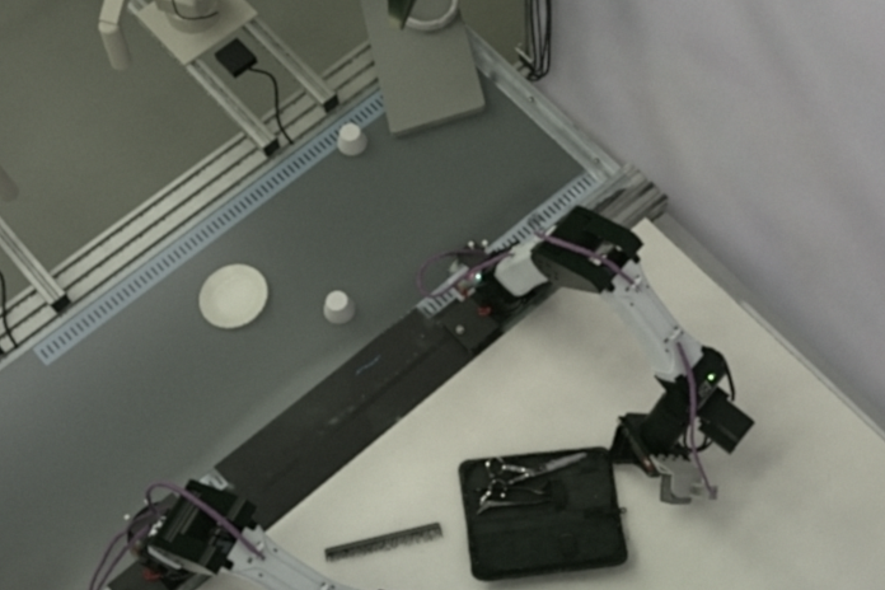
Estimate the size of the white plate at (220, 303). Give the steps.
Actual span ~ 10.8 cm
Edges: (199, 296), (267, 296)
Apparent span = 267 - 199 = 68 px
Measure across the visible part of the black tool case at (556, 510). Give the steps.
Actual span ~ 22.4 cm
Edges: (465, 522), (619, 503)
Apparent span = sqrt((619 - 465)**2 + (522 - 503)**2) = 155 px
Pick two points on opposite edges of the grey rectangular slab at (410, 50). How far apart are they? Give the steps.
Actual span ~ 16.2 cm
Edges: (374, 60), (467, 37)
Apparent span = sqrt((467 - 374)**2 + (60 - 37)**2) = 96 px
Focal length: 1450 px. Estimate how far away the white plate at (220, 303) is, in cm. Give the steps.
Distance from the camera = focal length * actual span / apparent span = 1450 * 10.8 / 68 = 230.3 cm
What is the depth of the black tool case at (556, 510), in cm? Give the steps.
Distance from the camera = focal length * actual span / apparent span = 1450 * 22.4 / 155 = 209.5 cm
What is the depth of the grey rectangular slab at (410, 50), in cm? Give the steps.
Distance from the camera = focal length * actual span / apparent span = 1450 * 16.2 / 96 = 244.7 cm
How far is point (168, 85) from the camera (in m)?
3.325
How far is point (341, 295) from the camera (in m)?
2.220
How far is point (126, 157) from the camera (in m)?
3.245
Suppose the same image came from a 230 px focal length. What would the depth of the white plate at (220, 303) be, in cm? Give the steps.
Distance from the camera = focal length * actual span / apparent span = 230 * 10.8 / 68 = 36.5 cm
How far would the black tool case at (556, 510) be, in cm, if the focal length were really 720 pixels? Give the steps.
Distance from the camera = focal length * actual span / apparent span = 720 * 22.4 / 155 = 104.1 cm
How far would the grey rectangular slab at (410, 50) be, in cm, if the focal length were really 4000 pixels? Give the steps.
Distance from the camera = focal length * actual span / apparent span = 4000 * 16.2 / 96 = 675.0 cm
